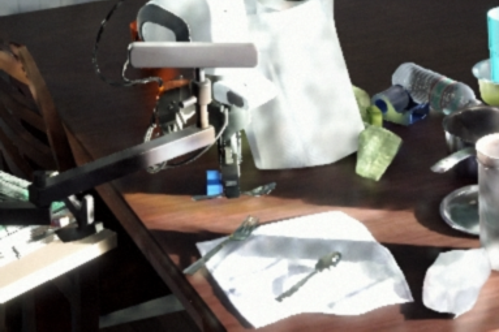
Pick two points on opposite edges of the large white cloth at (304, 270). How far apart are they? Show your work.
Real size ≈ 27.6 cm
Edge pixels: (222, 289), (389, 252)
Apparent size = sqrt((389 - 222)^2 + (289 - 252)^2) = 171 px
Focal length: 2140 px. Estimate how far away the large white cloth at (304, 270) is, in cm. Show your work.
Depth = focal length * real size / apparent size = 2140 * 27.6 / 171 = 345.4 cm
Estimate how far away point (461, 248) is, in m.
3.391
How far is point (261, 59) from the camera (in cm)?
355.4
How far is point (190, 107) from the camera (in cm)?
326.3
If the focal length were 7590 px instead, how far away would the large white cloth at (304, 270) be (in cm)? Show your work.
Depth = focal length * real size / apparent size = 7590 * 27.6 / 171 = 1225.1 cm
